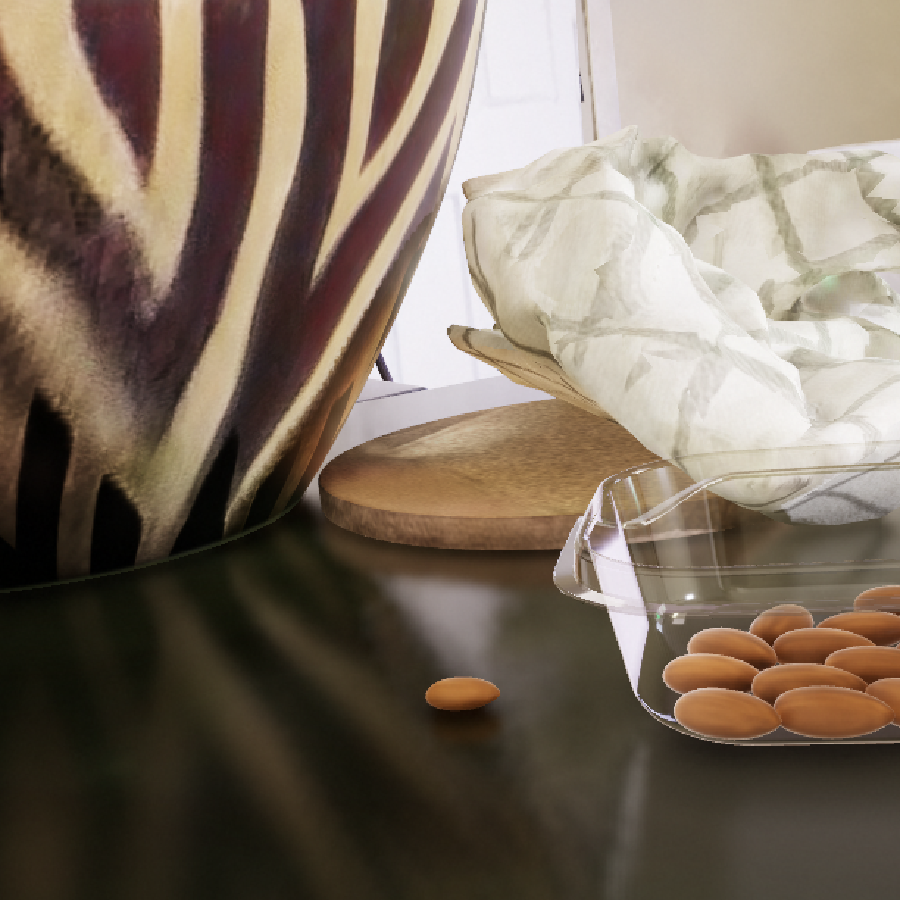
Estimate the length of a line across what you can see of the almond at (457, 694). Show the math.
Actual size ≈ 1.4 cm
Opposite edges: (426, 694), (499, 694)
Size in the image = 499 − 426 = 73 px
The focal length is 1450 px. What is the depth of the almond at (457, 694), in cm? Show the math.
Distance from the camera = focal length × actual size / size in the image = 1450 × 1.4 / 73 = 27.8 cm
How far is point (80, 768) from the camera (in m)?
0.275
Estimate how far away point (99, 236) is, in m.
0.339
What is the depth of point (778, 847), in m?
0.213
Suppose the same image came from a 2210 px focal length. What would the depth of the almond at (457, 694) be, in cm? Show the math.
Distance from the camera = focal length × actual size / size in the image = 2210 × 1.4 / 73 = 42.4 cm
